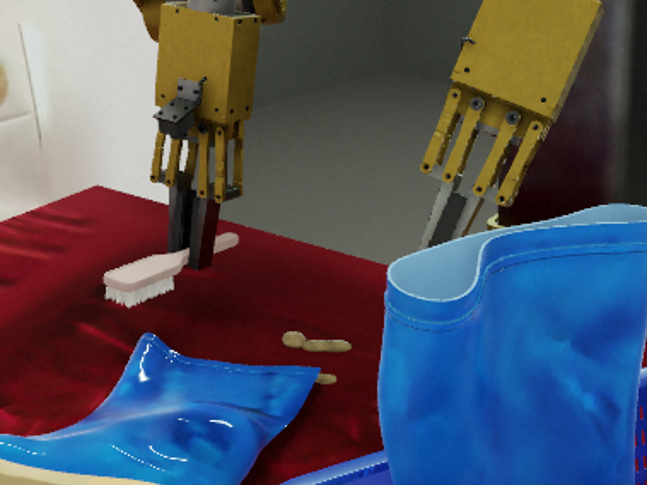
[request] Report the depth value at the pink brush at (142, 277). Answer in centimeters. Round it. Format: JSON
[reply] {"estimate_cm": 99}
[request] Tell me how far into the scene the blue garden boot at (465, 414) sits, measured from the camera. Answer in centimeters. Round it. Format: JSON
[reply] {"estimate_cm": 57}
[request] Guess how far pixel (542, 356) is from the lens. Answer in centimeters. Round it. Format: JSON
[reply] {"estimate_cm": 60}
